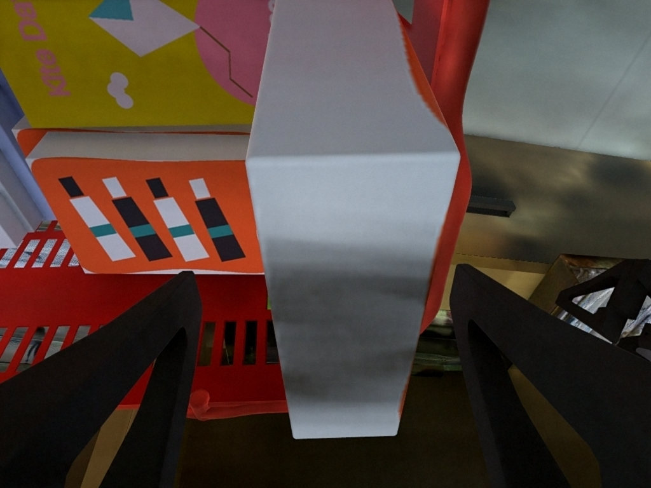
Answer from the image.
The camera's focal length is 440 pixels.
[request] Which of the spot at (32,314) and the spot at (166,449) is the camera farther from?
[reply] the spot at (32,314)
[request] Which of the spot at (430,272) and the white paint box located at (33,215) is the camera farther from?
[reply] the white paint box located at (33,215)
[request] Which of the spot at (20,186) and the spot at (175,164) is the camera farther from?
[reply] the spot at (20,186)
[request] Which of the spot at (57,318) and the spot at (295,170) is the camera farther from?
[reply] the spot at (57,318)
[request] Distance of the white paint box located at (33,215) relative to the spot at (57,318) in cm?
[reply] 9.7 centimeters
